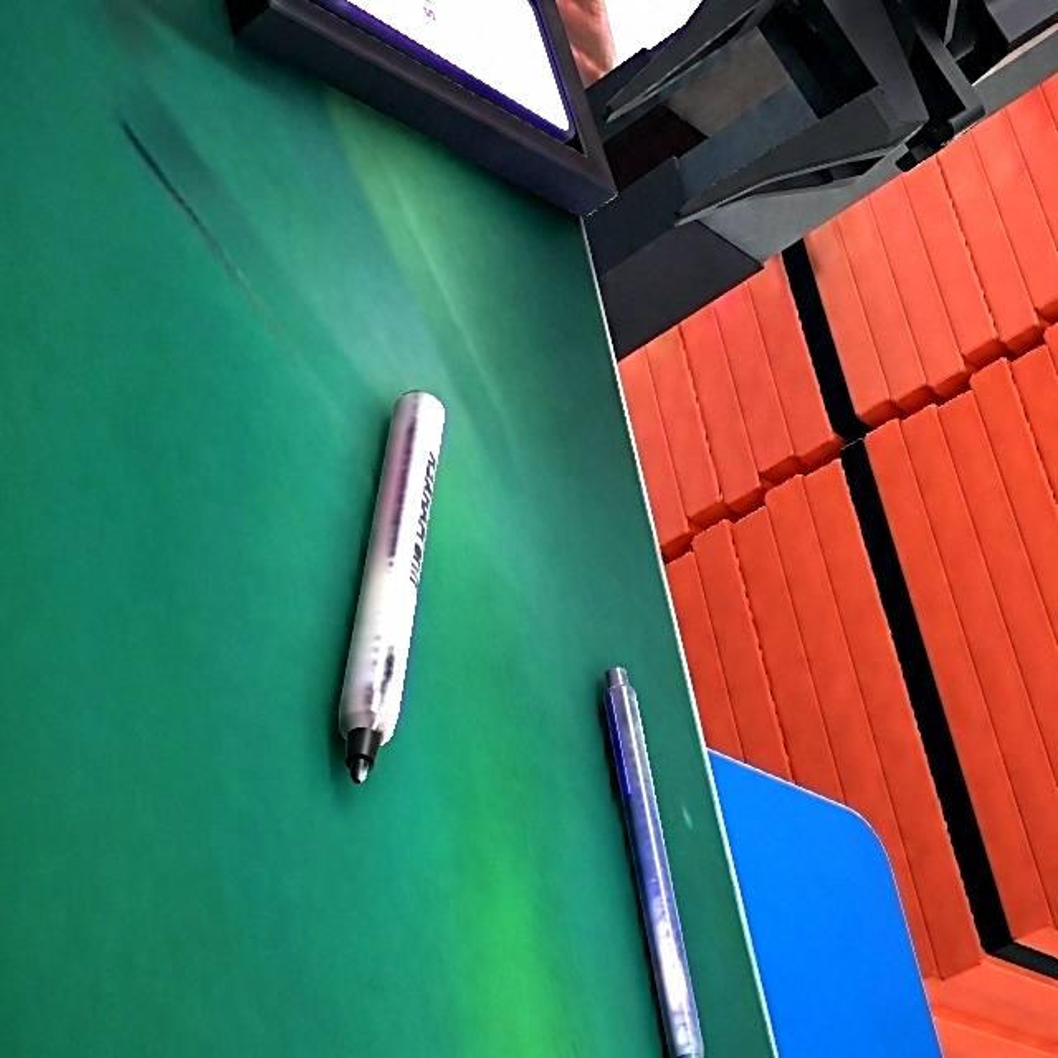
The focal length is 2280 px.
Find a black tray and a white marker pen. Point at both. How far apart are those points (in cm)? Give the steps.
Black tray: pixel (552, 167), depth ~ 87.5 cm
White marker pen: pixel (369, 710), depth ~ 61.9 cm
Offset in the image plane ~ 19.5 cm
Depth offset = 87.5 - 61.9 = 25.6 cm
Straight-line distance = sqrt(offset in the image plane**2 + depth offset**2) = sqrt(19.5**2 + 25.6**2) = 32.2 cm
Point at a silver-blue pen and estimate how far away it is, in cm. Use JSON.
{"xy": [655, 863], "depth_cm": 70.5}
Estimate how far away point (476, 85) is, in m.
0.85
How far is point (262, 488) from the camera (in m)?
0.66
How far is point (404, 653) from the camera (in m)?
0.64
